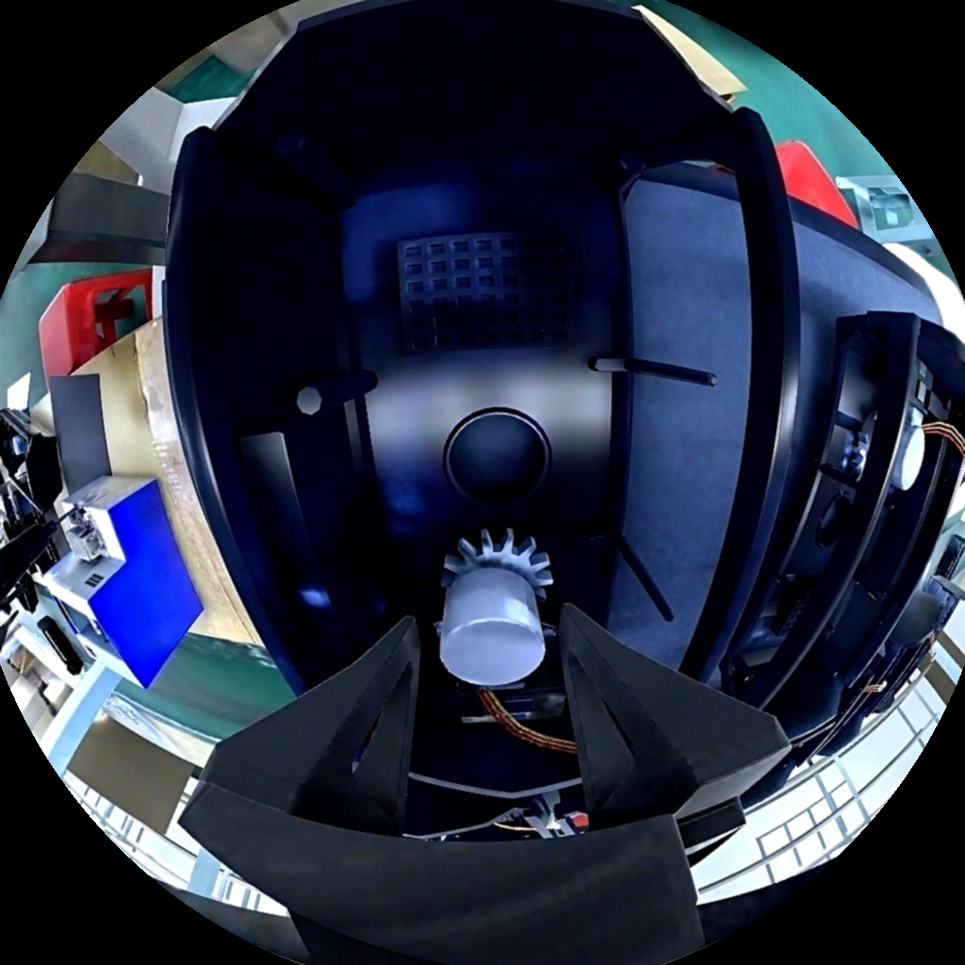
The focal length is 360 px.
Aligning the TCP with the spot at pixel (353, 493) requires a shift to the left.
Aligning the TCP with the spot at pixel (580, 312) requires a shift to the right.
Aligning the TCP with the spot at pixel (156, 330) requires a shift to the left.
In this camera frame, the fingers aim at the spot at pixel (156, 330) once they move up.
The spot at pixel (353, 493) sits 10.3 cm from the camera.
